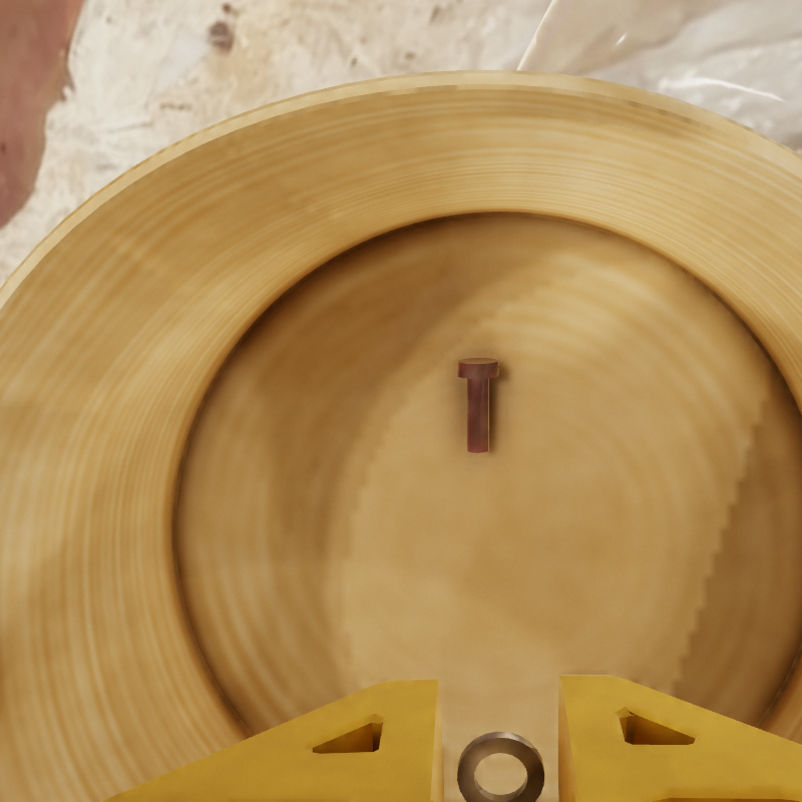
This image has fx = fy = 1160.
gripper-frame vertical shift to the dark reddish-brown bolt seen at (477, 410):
Down by 4.9 cm.
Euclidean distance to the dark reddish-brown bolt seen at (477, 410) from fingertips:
13.8 cm.
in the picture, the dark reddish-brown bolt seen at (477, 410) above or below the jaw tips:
Above.
